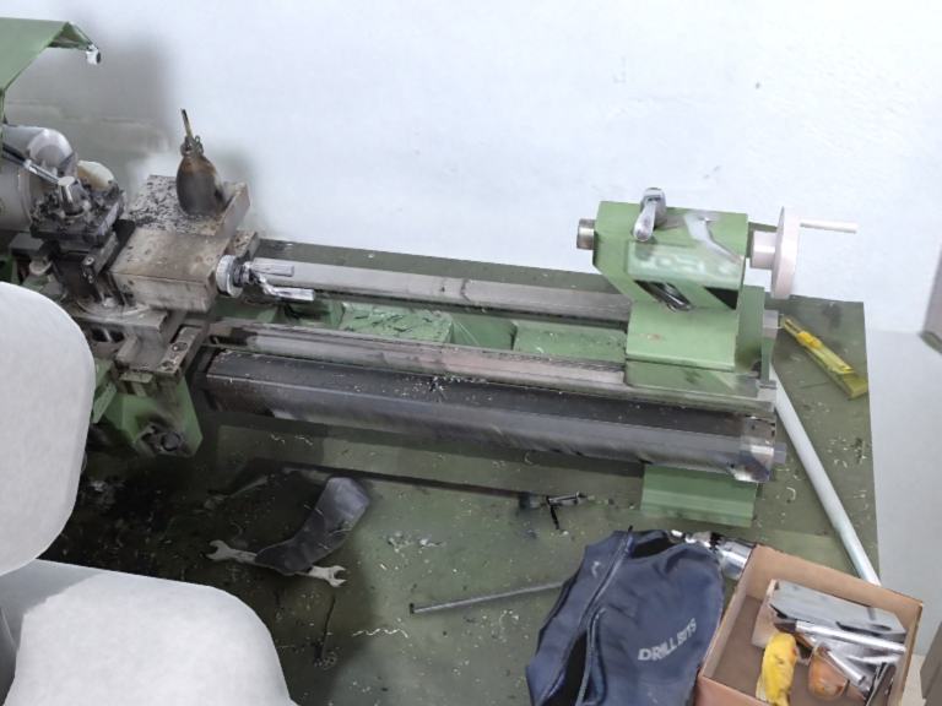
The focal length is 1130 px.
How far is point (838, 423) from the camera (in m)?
1.21
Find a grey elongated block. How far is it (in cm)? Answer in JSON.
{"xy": [862, 622], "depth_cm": 96.3}
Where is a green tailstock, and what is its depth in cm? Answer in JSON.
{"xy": [702, 251], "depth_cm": 96.6}
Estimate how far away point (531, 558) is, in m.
1.09
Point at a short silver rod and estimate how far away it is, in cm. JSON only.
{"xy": [839, 658], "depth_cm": 96.4}
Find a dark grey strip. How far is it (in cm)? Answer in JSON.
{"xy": [339, 509], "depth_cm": 114.2}
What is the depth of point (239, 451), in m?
1.21
